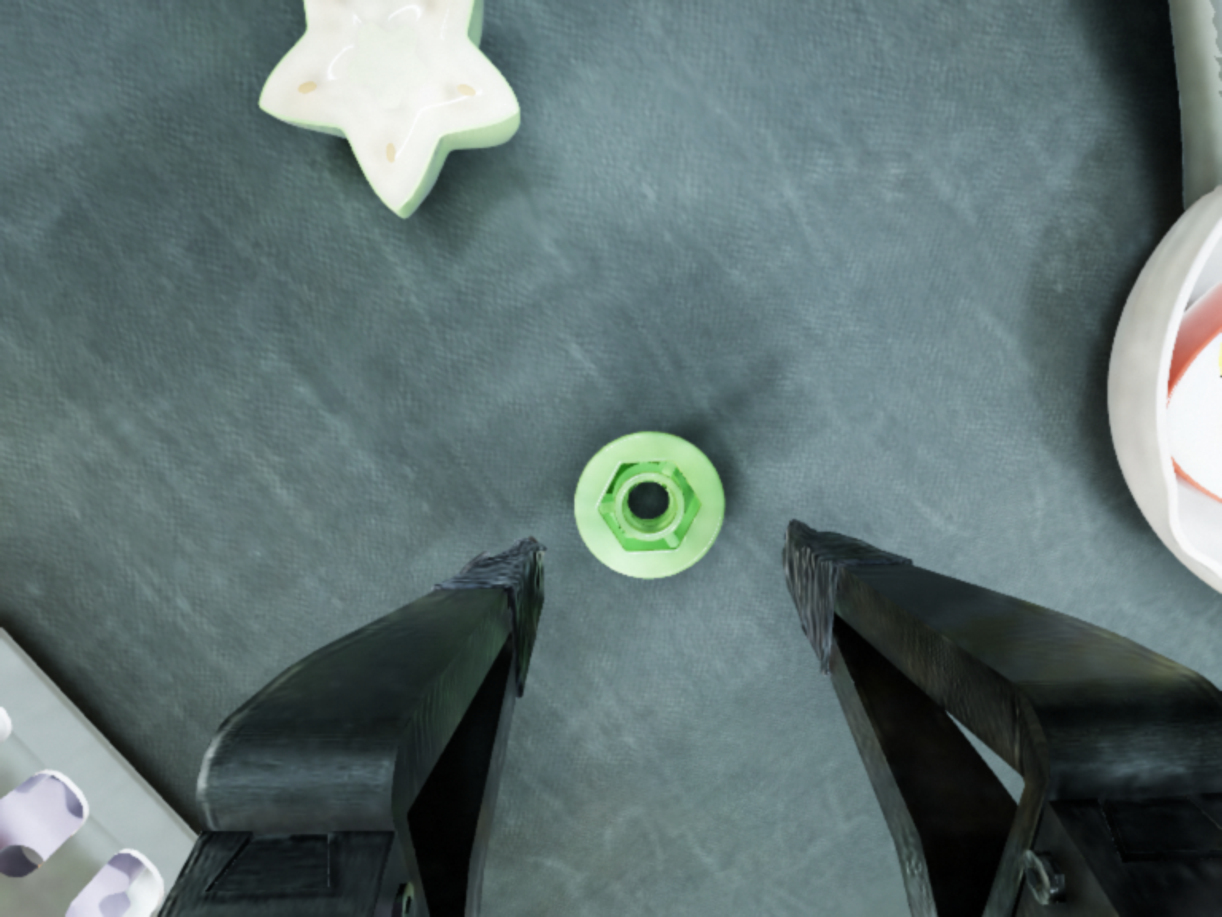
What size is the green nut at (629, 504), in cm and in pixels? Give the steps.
Physical size ≈ 3.4 cm
Edges: (574, 504), (723, 504)
Size in pixels = 723 - 574 = 149 px
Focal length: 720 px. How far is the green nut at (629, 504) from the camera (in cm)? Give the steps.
Distance from the camera = focal length · physical size / size in pixels = 720 · 3.4 / 149 = 16.4 cm
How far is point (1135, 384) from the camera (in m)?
0.148
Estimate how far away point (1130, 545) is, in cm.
18.0
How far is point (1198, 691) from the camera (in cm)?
7.2
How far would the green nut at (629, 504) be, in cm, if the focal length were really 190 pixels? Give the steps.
Distance from the camera = focal length · physical size / size in pixels = 190 · 3.4 / 149 = 4.3 cm
